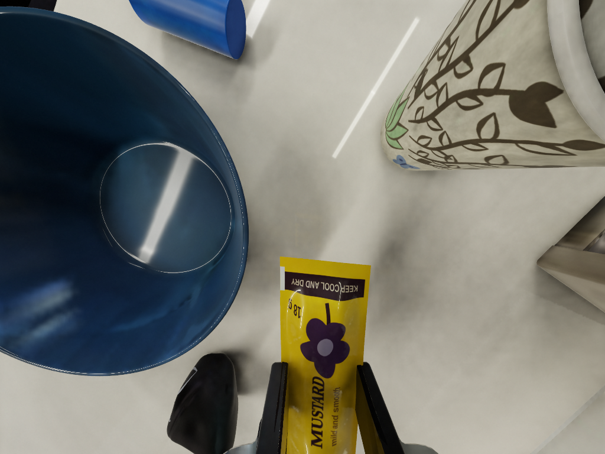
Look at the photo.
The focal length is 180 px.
> Out of the point at [584, 225] and the point at [546, 334], which is closer in?
The point at [584, 225] is in front.
> Out of the point at [322, 383] and the black wedge at pixel [210, 381], which is closer in?
The point at [322, 383] is in front.
> Out of the point at [354, 385] and the point at [376, 222], which is closer in?
The point at [354, 385] is in front.
> Out of the point at [155, 43] and the point at [302, 284], which is closer in?
The point at [302, 284] is in front.
> How far are the black wedge at pixel [210, 381] and the point at [546, 334] from each other? I need it in cm.
Just about 31.2 cm.
> How far are the point at [584, 225] and the point at [322, 383] from each other? I need it in cm.
About 24.8 cm apart.
> If you stretched a string from the point at [155, 43] straight to the point at [354, 385], how long would it be? I need it in cm.
roughly 24.4 cm
